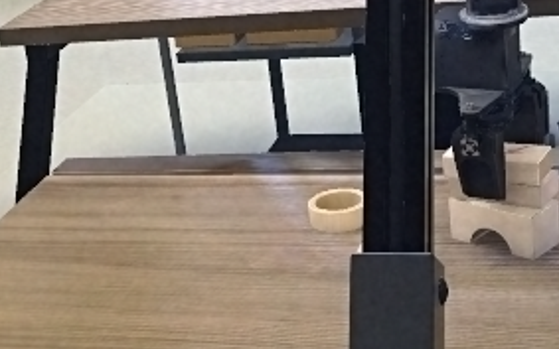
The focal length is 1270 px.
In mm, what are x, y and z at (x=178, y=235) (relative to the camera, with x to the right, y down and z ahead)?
(-70, 43, 886)

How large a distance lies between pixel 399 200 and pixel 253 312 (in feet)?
1.21

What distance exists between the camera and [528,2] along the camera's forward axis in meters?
0.85

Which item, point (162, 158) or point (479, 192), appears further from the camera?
point (162, 158)

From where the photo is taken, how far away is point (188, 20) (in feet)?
2.98

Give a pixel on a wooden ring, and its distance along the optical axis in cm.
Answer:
(346, 213), 85.4 cm

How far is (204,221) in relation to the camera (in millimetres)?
903

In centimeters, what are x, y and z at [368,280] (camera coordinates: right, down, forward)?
(2.8, 3.4, 40.4)

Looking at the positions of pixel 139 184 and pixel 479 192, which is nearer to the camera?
pixel 479 192

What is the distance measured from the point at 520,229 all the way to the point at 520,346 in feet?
0.35

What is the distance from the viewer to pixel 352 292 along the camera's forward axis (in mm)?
404

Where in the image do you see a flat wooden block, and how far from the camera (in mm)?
[518, 170], 786 mm

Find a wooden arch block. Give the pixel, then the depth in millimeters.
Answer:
[504, 219], 793 millimeters

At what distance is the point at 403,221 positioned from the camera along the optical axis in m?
0.41

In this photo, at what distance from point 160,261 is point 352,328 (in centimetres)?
46.0

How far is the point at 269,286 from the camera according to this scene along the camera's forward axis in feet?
2.62

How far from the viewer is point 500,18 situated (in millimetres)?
751

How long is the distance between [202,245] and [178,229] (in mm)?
36

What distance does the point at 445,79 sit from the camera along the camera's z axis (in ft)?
2.58
